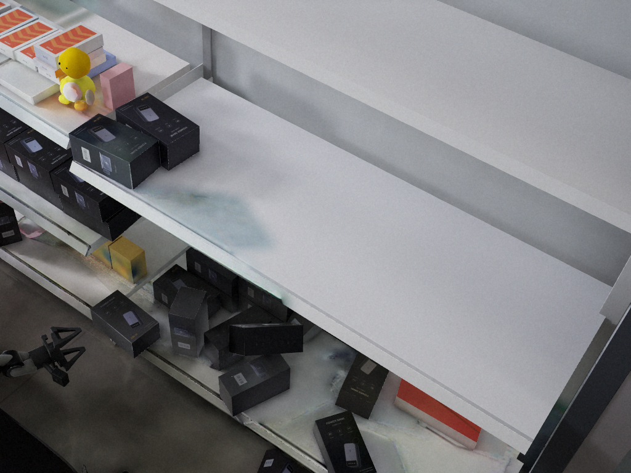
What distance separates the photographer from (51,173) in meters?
1.962

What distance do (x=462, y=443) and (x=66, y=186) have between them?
1.250 meters

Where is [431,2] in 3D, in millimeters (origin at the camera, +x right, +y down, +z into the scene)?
(231, -467, 1487)

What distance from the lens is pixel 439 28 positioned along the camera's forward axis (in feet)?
4.654

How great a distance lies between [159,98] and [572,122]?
1118 millimetres

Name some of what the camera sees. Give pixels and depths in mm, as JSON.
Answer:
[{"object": "black box", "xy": [95, 138], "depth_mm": 1691}, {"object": "flat white box", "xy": [20, 75], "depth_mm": 1878}, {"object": "yellow plush toy", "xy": [74, 61], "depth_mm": 1742}, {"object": "power bank box", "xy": [139, 329], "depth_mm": 2098}]

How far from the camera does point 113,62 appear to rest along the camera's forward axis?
1.963 m

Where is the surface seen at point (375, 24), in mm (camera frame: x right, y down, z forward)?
(113, -400, 1409)

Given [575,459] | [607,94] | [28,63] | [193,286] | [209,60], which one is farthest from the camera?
[193,286]

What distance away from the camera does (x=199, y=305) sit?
203.3 centimetres

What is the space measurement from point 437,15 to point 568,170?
1.550ft

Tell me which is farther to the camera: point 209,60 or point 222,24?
point 209,60

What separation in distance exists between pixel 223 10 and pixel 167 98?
62.9 cm

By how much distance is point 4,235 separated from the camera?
2339 millimetres

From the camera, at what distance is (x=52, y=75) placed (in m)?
1.833

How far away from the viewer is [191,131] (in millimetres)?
1734

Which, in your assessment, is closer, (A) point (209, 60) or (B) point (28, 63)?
(B) point (28, 63)

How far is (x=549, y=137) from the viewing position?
120.4 cm
